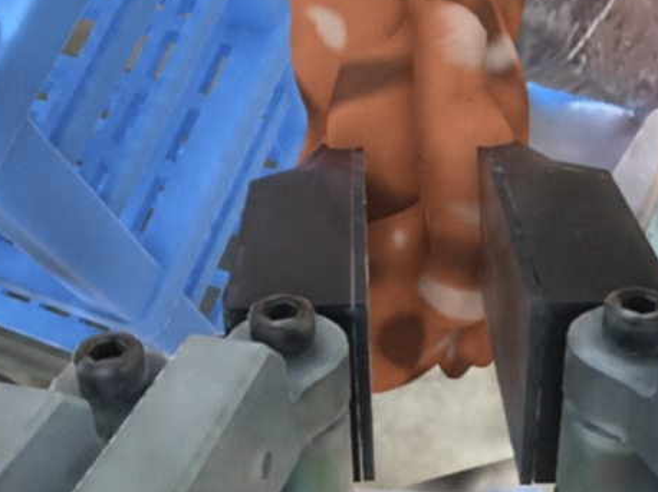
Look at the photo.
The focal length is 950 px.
Is it more than 0.17 m from the camera to the spot at column 75, row 388? (Y/N)
N.

What's the depth of the spot at column 463, row 294 in this frame?
0.121 m.

camera to the spot at column 298, row 72 distance pls
0.124 m.

Quick one: depth of the spot at column 211, row 102?
0.385 m.

What's the distance to the spot at column 456, row 52 from the camera position?
0.116 m.

How far off is the spot at column 198, row 111 from whoever took this picture?
0.386 m.

